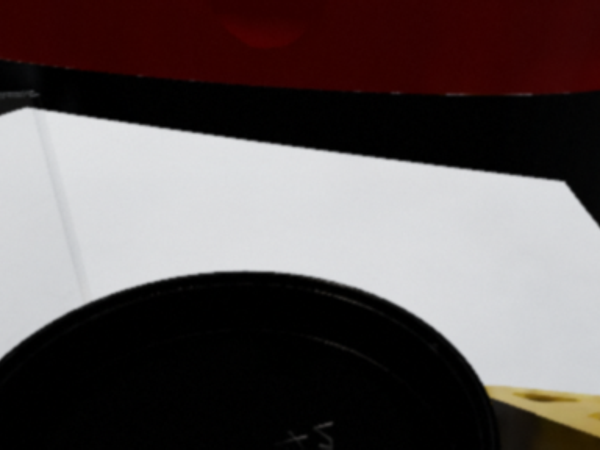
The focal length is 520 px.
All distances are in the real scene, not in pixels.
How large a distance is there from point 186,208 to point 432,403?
27.3 cm

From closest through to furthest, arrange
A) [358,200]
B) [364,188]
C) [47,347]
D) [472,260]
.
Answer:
[47,347]
[472,260]
[358,200]
[364,188]

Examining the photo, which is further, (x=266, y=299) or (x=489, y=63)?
(x=266, y=299)

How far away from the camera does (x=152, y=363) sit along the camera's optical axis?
73 mm

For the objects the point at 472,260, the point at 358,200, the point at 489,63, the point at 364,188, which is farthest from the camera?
the point at 364,188

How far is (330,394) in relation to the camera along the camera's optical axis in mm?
68

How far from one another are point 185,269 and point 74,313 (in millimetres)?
188

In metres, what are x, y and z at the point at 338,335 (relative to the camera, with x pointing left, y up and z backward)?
(-0.006, -0.016, -0.078)

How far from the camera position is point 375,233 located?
0.316m

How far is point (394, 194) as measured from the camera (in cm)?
38.0

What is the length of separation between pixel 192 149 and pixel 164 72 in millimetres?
428

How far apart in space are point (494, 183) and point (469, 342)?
8.98 inches

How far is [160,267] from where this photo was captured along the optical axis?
25.2 centimetres

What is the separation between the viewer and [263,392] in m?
0.068

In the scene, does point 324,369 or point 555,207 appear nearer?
point 324,369

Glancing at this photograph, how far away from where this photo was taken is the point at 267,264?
266 mm

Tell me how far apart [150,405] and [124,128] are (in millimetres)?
438

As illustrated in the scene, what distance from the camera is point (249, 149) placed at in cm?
44.6

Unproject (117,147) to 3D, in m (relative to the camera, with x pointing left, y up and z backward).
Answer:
(0.148, 0.063, -0.417)

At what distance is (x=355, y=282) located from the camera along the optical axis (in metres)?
0.260

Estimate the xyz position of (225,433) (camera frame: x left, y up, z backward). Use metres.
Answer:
(0.009, -0.025, -0.061)

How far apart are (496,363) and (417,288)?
0.058 metres
